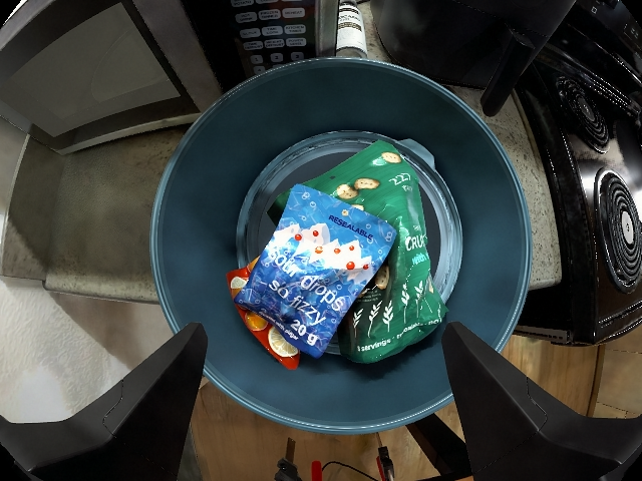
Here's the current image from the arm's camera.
How far from the camera would you say the blue snack bag at (310, 274) is (centimetres)? Number only.
Answer: 18.4
Depth comparison between the red snack bag at (251, 321) and the surface at (264, 455): which is farther?
Answer: surface at (264, 455)
Tell me the distance between the red snack bag at (251, 321) and the blue snack bag at (310, 274). (in centimetres) Number only.
Answer: 7.1
Length of the straight line joining the air fryer basket at (485, 37) and the surface at (569, 223) (centimetres)? Number only.
Answer: 29.5
Please report the distance between the lens and the air fryer basket at (485, 37). (in centimetres) Number only.
Answer: 22.6
From where this photo was taken, how far away is the surface at (323, 270) (centimetres)? Number only.
Answer: 18.5
For this image, determine the depth of the surface at (479, 64). (in centimetres) Number only.
Answer: 27.6
